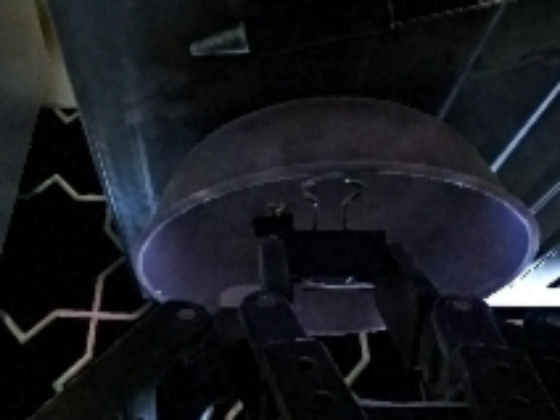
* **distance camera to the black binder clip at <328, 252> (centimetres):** 16.3
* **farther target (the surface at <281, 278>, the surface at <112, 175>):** surface at <112, 175>
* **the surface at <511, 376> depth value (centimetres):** 9.7
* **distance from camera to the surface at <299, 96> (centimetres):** 15.6
